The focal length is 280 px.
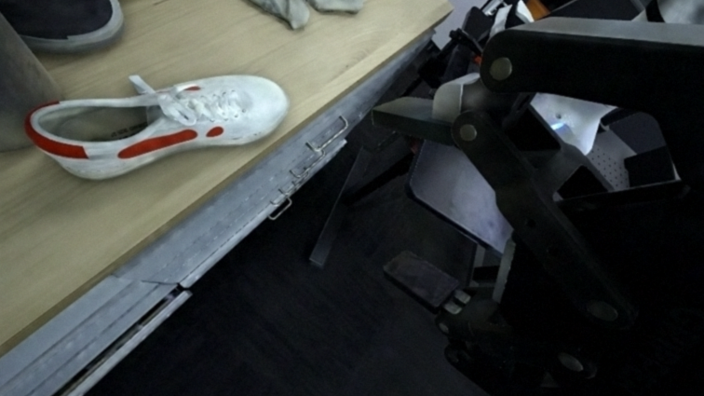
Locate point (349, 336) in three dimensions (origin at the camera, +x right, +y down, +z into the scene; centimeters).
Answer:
(-0.9, 60.1, 122.3)

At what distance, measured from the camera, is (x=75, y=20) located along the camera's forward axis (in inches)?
11.43

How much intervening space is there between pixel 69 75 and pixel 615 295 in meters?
0.46

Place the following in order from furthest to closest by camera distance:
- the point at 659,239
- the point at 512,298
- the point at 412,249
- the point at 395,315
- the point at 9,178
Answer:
the point at 412,249 > the point at 395,315 > the point at 9,178 > the point at 512,298 > the point at 659,239

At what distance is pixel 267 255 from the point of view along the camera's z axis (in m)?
1.18

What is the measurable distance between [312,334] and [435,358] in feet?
2.09

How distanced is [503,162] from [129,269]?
1.277ft

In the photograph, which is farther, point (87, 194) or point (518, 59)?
point (87, 194)

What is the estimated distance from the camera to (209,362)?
3.266ft

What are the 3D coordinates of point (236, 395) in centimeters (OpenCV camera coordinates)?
(-40.7, 70.1, 100.3)

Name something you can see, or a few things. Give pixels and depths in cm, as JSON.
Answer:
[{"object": "white shoe", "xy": [196, 121], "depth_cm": 27.2}, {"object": "drawer", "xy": [291, 170], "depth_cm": 65.7}]

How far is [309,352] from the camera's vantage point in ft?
3.74

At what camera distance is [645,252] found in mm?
64

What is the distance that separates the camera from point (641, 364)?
0.248ft

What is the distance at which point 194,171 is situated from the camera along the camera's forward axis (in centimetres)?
32.7

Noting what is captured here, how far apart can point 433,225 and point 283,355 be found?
98.3cm

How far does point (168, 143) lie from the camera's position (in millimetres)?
280

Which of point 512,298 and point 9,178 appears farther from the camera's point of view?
point 9,178
